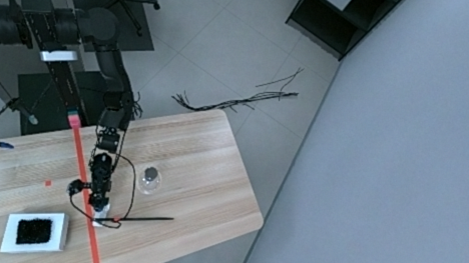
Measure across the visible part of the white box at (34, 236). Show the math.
Real size ~ 11.7 cm
Endpoints: (34, 214), (34, 251)
Apparent size = 251 - 214 = 37 px
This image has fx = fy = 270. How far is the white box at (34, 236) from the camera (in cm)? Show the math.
Distance = focal length * real size / apparent size = 270 * 11.7 / 37 = 85.4 cm
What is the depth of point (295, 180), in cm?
190.2
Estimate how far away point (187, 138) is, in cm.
122.8
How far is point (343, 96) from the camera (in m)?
2.110
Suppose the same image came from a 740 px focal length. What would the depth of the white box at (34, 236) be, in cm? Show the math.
Distance = focal length * real size / apparent size = 740 * 11.7 / 37 = 234.0 cm
